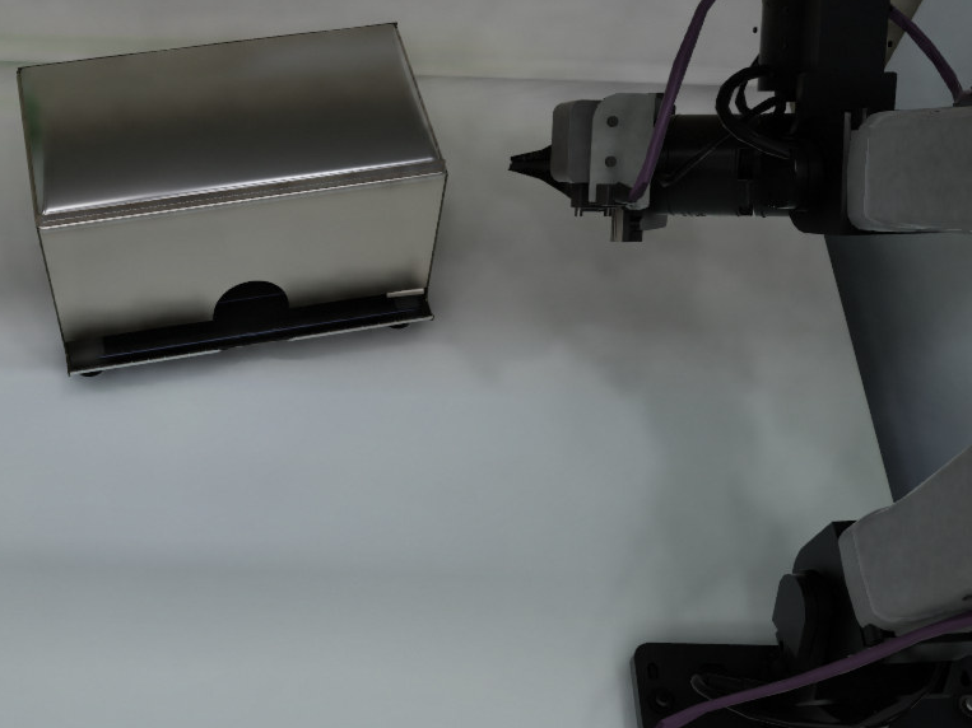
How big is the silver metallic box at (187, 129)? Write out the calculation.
Actual size ≈ 23.4 cm
Opposite edges: (25, 151), (422, 98)
Size in the image = √((422 − 25)² + (151 − 98)²) = 401 px
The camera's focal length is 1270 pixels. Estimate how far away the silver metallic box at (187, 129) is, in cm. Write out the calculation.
Distance from the camera = focal length × actual size ÷ size in the image = 1270 × 23.4 ÷ 401 = 74.1 cm
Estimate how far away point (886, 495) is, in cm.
81.8
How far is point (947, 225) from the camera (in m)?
0.533
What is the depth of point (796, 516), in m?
0.807
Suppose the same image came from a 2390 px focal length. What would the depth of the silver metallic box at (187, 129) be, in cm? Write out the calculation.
Distance from the camera = focal length × actual size ÷ size in the image = 2390 × 23.4 ÷ 401 = 139.5 cm
